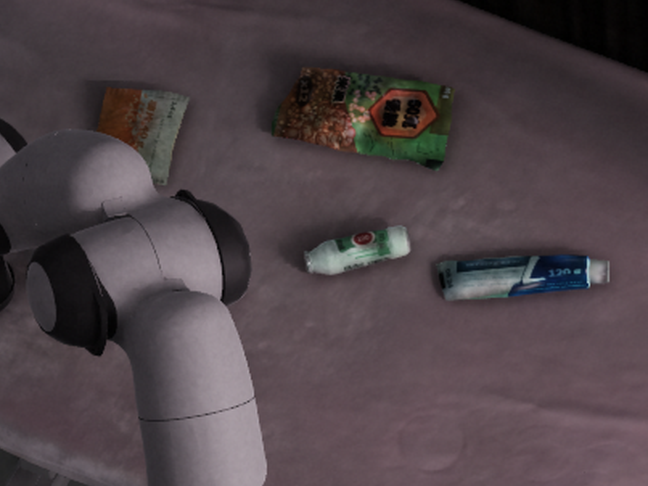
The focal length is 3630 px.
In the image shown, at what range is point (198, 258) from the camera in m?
3.414

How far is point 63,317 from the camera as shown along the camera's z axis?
132.86 inches

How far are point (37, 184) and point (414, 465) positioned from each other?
614mm

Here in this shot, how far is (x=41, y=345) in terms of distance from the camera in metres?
4.015

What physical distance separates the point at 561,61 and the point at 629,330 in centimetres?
38.1

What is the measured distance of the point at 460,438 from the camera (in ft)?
12.787

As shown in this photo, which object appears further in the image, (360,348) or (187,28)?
(187,28)

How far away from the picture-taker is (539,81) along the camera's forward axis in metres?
4.164

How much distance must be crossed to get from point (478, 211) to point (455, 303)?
0.125 metres

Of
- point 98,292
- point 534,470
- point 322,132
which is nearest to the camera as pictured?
point 98,292

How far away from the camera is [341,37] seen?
4.224 metres

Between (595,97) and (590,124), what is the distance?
0.129 ft

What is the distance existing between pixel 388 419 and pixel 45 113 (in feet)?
1.930

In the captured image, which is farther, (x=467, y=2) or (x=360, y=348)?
(x=467, y=2)

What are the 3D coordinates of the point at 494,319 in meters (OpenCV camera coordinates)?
(0.187, 0.084, 3.981)

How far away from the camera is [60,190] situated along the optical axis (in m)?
3.457

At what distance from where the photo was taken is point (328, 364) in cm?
396.7

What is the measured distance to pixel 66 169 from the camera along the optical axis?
3.453 meters

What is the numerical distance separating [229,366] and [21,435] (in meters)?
0.656

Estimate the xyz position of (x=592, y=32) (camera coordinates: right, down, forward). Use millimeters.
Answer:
(314, -245, 4240)

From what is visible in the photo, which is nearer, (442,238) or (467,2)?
(442,238)

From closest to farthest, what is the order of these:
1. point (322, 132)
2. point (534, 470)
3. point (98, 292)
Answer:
point (98, 292), point (534, 470), point (322, 132)

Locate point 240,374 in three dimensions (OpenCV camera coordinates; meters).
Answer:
(-0.077, 0.121, 3.357)
